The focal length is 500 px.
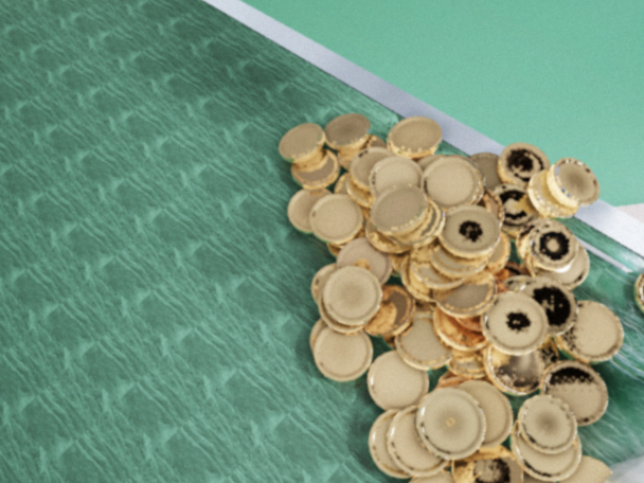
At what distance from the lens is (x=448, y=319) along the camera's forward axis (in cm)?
60.7

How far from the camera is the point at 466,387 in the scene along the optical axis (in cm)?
57.5

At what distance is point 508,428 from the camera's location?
55.1cm

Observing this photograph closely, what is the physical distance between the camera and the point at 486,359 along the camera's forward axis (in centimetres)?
58.0

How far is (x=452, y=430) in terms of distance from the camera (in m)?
0.539

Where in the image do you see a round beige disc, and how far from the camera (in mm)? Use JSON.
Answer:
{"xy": [424, 356], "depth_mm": 596}

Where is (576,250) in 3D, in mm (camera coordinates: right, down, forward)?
(311, 11, 608)

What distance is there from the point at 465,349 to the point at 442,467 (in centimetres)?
13.2

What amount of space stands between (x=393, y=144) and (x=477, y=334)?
285mm

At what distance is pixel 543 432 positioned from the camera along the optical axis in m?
0.546

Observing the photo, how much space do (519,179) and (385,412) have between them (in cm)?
36.0

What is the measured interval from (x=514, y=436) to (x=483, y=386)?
6.2cm

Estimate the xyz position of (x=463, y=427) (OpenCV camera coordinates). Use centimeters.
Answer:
(15.2, 20.0, 53.9)

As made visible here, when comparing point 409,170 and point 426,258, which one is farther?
point 409,170

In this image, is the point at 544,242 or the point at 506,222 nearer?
the point at 544,242

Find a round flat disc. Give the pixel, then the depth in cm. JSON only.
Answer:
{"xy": [551, 426], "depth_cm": 54.7}

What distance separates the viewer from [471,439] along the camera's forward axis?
533 mm

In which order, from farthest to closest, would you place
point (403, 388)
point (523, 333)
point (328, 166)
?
1. point (328, 166)
2. point (403, 388)
3. point (523, 333)

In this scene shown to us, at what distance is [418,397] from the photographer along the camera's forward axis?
0.596 meters
